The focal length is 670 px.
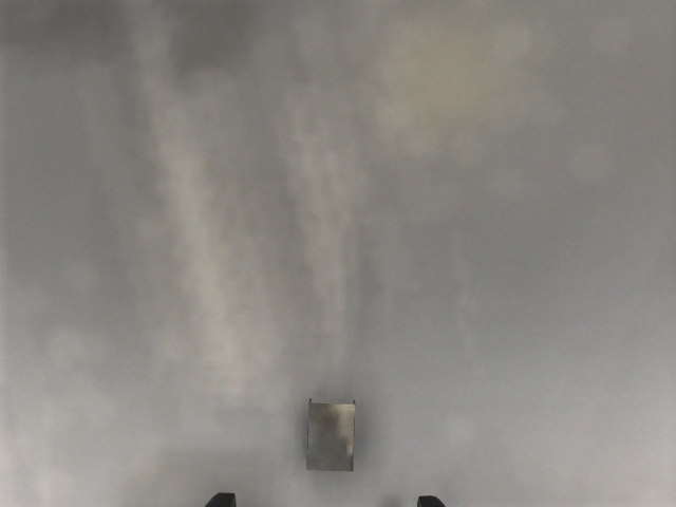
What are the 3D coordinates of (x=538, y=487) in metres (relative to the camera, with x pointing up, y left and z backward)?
(-0.045, -0.039, -0.131)

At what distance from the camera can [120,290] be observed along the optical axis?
0.432ft

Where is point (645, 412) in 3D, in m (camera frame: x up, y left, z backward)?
(-0.031, -0.060, -0.131)

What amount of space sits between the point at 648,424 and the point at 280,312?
75 mm

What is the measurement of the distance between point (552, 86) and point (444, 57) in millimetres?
22

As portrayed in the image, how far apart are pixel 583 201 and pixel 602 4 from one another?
3.9 cm

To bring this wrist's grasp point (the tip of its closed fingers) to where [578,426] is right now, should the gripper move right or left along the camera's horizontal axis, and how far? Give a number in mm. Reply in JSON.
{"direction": "right", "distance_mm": 49}

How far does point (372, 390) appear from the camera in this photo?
131mm

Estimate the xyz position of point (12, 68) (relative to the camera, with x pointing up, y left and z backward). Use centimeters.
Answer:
(3.7, 6.4, -13.3)

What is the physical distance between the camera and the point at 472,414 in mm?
131

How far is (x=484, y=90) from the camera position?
132 millimetres

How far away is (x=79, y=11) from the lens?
13.3cm

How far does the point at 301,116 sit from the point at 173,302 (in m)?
0.044

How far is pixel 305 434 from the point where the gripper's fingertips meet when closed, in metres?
0.024

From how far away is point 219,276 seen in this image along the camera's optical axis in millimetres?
132

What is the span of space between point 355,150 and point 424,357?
0.043 meters

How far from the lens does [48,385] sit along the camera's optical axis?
13.1 centimetres

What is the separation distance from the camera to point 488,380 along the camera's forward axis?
13.1 centimetres

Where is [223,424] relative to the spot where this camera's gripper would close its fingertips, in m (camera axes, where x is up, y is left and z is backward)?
(0.010, 0.020, -0.023)

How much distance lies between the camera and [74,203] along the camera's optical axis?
132 millimetres

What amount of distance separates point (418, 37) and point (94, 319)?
0.277 feet
